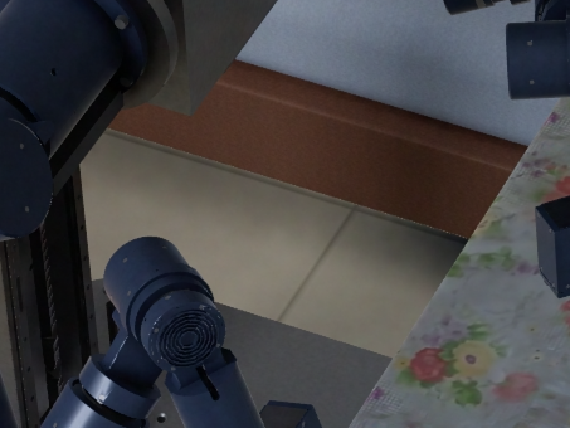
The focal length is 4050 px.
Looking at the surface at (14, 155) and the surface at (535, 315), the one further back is the surface at (535, 315).
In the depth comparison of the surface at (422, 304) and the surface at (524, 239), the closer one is the surface at (524, 239).
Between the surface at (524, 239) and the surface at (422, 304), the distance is 1.00 m.
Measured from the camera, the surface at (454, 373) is 3.63 m away.
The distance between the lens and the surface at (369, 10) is 4.50 m.
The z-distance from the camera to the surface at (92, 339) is 3.96 m.
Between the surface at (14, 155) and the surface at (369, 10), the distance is 1.43 m.
